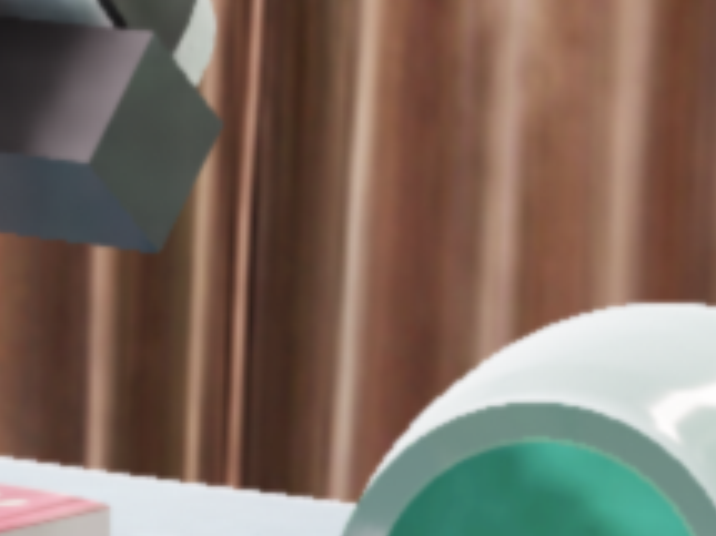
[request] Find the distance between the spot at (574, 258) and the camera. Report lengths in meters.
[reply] 1.49 m
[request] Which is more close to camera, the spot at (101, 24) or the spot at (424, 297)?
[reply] the spot at (101, 24)
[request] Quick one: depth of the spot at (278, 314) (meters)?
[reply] 1.51 m
